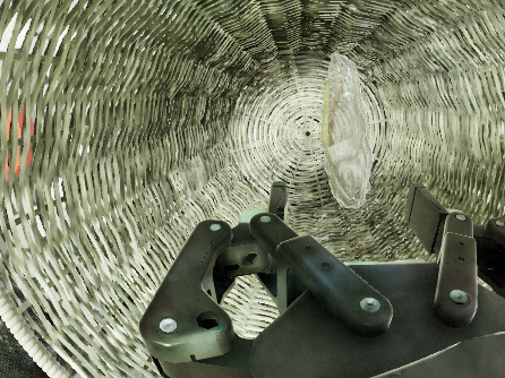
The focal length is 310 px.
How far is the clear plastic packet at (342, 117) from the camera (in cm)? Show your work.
Real size ~ 15.8 cm
Edges: (332, 54), (357, 208)
Size in the image = sqrt((357 - 332)**2 + (208 - 54)**2) = 156 px
Distance = focal length * real size / size in the image = 310 * 15.8 / 156 = 31.4 cm
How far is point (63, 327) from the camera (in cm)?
10.6
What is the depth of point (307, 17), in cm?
20.8
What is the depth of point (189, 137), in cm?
24.7
